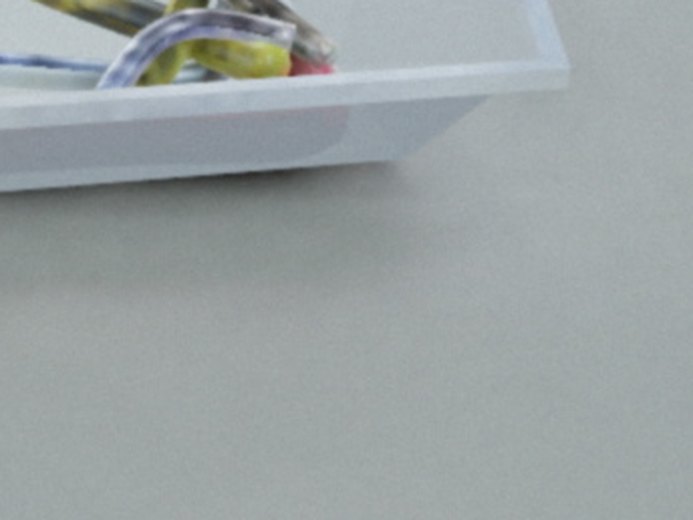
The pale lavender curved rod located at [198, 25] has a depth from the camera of 26.0 cm.
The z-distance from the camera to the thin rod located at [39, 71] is 26.2 cm.
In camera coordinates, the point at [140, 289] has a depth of 23.3 cm.
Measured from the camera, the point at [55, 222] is 24.3 cm away.
